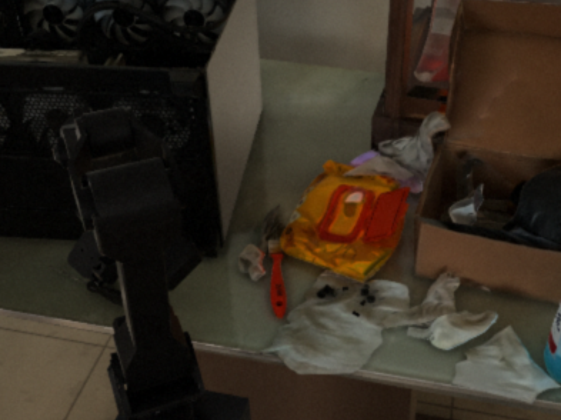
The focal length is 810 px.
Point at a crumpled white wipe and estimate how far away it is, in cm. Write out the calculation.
Position in the image: (458, 333)
Opposite edges: (427, 339), (497, 314)
Apparent size = sqrt((497 - 427)**2 + (339 - 314)**2) = 74 px
Physical size ~ 9.4 cm
Depth = focal length * physical size / apparent size = 810 * 9.4 / 74 = 102.9 cm
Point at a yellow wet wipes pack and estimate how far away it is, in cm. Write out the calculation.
Position in the image: (351, 219)
Opposite edges: (299, 200), (399, 238)
Apparent size = sqrt((399 - 299)**2 + (238 - 200)**2) = 107 px
Physical size ~ 16.0 cm
Depth = focal length * physical size / apparent size = 810 * 16.0 / 107 = 121.1 cm
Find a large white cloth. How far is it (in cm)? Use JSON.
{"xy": [350, 346], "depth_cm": 101.3}
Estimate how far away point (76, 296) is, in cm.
108.9
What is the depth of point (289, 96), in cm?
153.5
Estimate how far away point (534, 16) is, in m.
1.184
